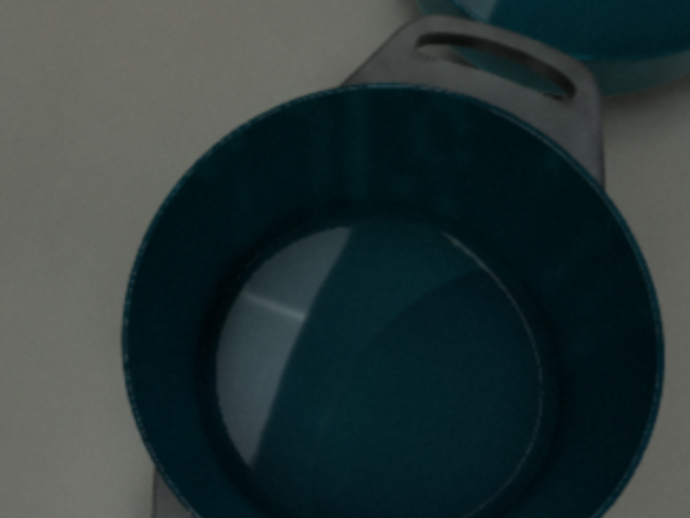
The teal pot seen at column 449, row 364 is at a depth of 276 millimeters.
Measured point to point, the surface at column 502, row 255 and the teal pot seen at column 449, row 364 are 36 millimeters apart.
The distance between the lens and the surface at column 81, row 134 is 294 millimeters.
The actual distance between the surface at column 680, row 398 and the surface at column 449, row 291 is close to 69 millimeters.
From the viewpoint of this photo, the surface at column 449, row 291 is 282 millimeters away.
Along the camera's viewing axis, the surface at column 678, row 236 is 287 millimeters out.
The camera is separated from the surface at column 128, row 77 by 300 millimeters.
